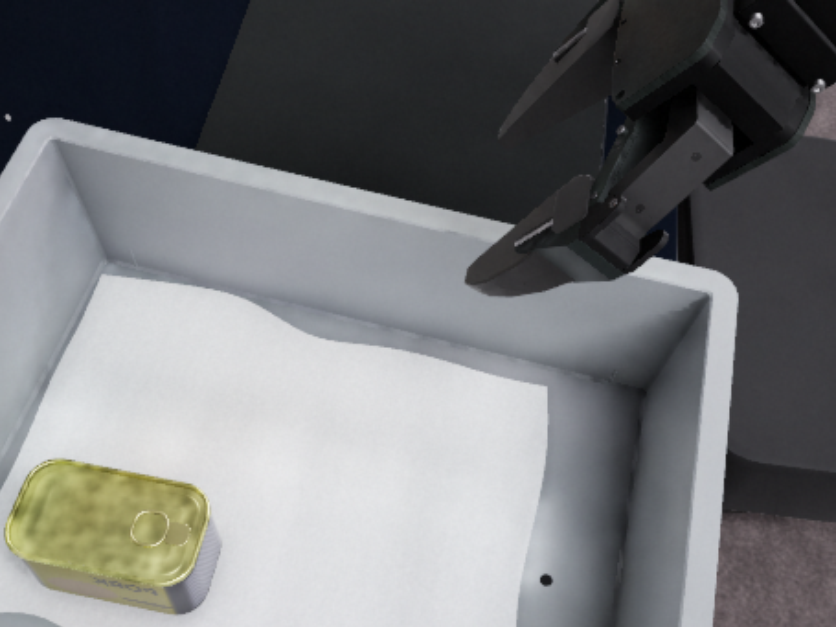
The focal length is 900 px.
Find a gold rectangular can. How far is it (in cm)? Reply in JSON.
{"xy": [76, 515], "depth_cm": 45.3}
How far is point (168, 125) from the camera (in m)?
0.67
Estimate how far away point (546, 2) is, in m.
0.75
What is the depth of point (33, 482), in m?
0.46
